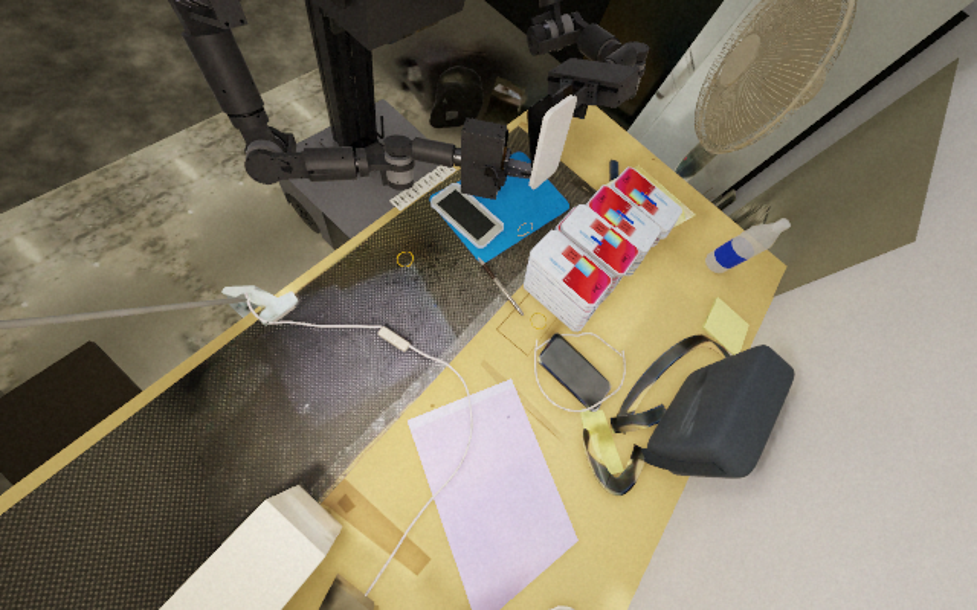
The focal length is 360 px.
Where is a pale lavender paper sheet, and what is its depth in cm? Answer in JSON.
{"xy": [486, 507], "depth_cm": 64.2}
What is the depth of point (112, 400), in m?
0.85
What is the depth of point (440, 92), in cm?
195.5
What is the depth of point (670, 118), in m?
1.60
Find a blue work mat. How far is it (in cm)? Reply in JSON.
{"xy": [518, 199], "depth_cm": 90.3}
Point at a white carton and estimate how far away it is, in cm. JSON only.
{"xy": [228, 575], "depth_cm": 40.4}
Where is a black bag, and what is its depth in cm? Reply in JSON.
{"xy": [730, 410], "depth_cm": 61.8}
